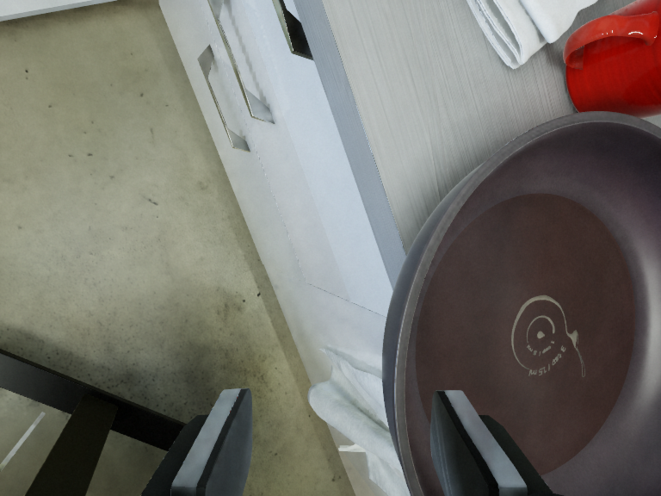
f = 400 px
If I'm looking through this camera, how far away is the black beam near (113, 413) (cm)? -> The depth is 92.6 cm.
If I'm looking through this camera, how far away is the drawer near (283, 164) (cm)? -> The depth is 54.7 cm.
If I'm looking through this camera, how far away is the spot at (126, 309) (cm)? -> The depth is 104.9 cm.
